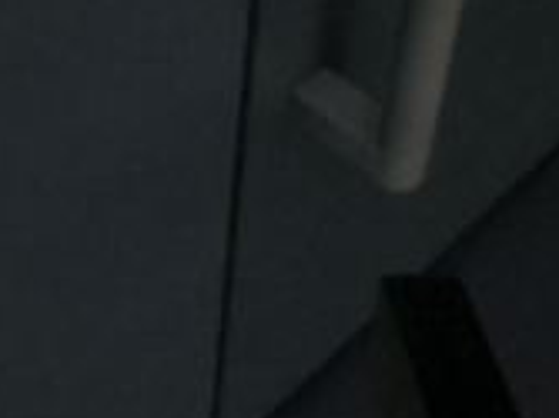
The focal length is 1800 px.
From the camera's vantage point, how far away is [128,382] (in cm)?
47.9

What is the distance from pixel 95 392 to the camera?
46.5 cm

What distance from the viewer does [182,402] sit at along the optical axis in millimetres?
520

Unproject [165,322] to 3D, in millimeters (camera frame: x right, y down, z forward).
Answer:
(-30, 30, 474)

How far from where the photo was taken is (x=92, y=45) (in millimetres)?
357

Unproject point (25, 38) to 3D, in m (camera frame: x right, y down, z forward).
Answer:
(-0.048, -0.032, 0.335)

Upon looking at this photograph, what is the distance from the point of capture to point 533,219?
0.670 meters

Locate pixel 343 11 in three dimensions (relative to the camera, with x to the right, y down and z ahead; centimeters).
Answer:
(1.6, -4.9, 44.5)

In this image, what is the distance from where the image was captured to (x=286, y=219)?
1.636 feet

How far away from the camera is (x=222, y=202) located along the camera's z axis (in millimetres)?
456

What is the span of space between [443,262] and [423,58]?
255 millimetres

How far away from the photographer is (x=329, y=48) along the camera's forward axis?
452 millimetres

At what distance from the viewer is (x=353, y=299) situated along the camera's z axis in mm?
588
